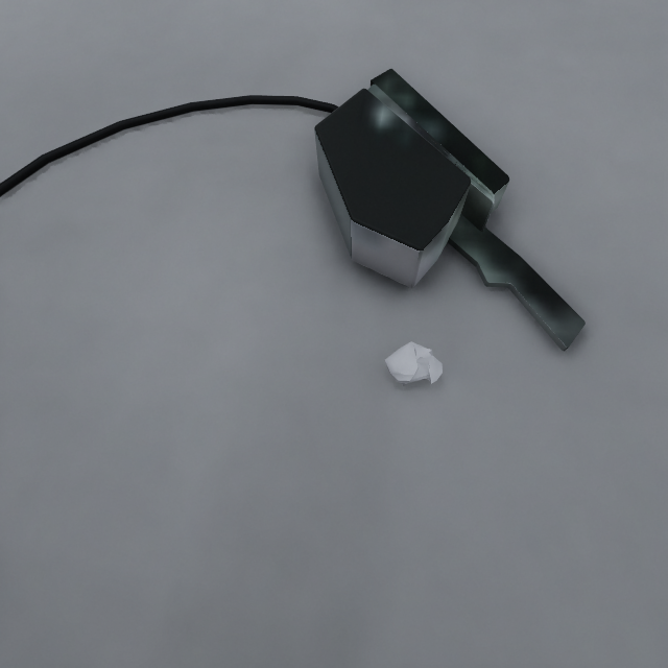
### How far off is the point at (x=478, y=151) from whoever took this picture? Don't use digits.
twenty centimetres

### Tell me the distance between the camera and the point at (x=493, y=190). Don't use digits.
nineteen centimetres

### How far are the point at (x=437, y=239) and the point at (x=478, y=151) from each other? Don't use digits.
six centimetres

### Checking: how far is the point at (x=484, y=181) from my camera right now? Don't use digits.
nineteen centimetres

